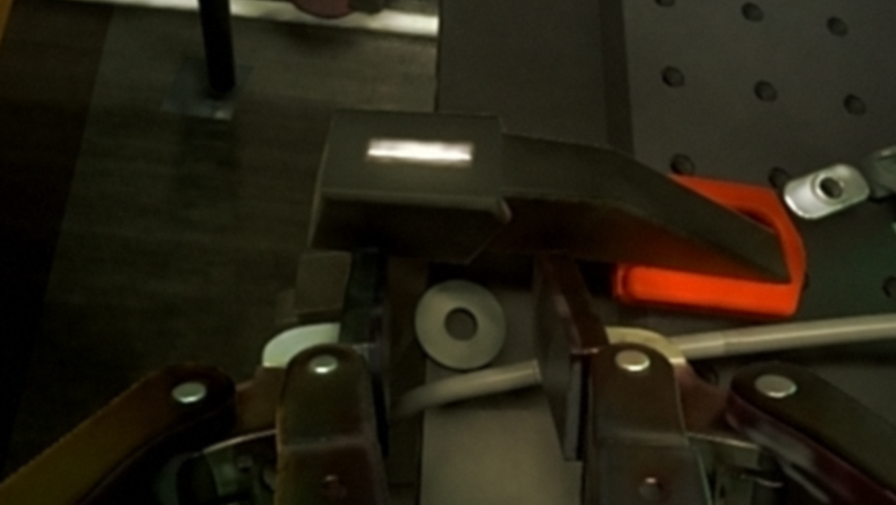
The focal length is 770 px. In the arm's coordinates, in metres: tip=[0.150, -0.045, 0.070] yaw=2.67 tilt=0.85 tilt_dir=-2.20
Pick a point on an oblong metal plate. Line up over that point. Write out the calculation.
Oblong metal plate: pixel (840, 175)
Where the gripper would land: (446, 307)
Error right in the picture: about 0.096 m
Error up in the picture: about 0.034 m
Picture right, in the arm's axes = (cos(yaw), sin(yaw)) = (cos(2.67), sin(2.67)) = (-0.891, 0.454)
Picture up, in the arm's axes = (-sin(yaw), cos(yaw)) = (-0.454, -0.891)
Move = error right * picture right + error up * picture up = 0.096 * (-0.891, 0.454) + 0.034 * (-0.454, -0.891) = (-0.101, 0.013) m
New position = tip + move = (0.150, -0.045) + (-0.101, 0.013) = (0.049, -0.032) m
Length of the move = sqrt((-0.101)^2 + 0.013^2) = 0.102 m
Lined up before moving (within 0.02 m)? 0.102 >= 0.02, so no
